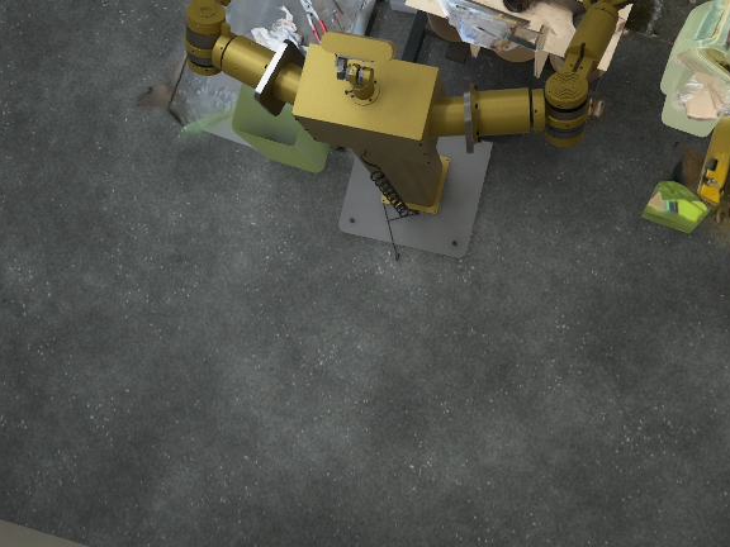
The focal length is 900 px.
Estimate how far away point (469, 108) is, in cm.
200.7
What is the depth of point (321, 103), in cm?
204.9
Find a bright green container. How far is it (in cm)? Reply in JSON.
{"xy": [686, 203], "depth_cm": 281.5}
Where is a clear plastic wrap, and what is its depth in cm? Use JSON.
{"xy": [721, 95], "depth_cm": 270.1}
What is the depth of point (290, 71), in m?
2.129
